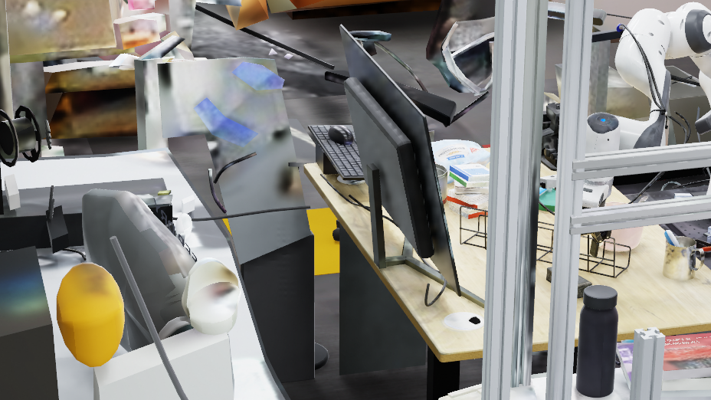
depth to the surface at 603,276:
4.12m
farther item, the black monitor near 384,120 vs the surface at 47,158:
The surface at 47,158
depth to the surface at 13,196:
4.31m
